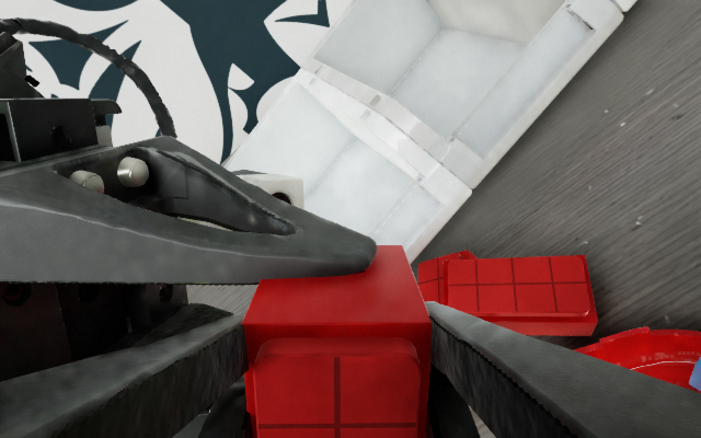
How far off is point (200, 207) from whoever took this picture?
0.120 metres
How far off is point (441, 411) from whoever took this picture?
0.075 metres
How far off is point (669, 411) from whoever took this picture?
0.033 metres
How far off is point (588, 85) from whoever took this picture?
0.260 metres
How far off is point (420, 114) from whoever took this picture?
0.348 metres
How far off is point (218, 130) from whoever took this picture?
0.607 metres
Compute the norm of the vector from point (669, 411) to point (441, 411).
0.047 metres
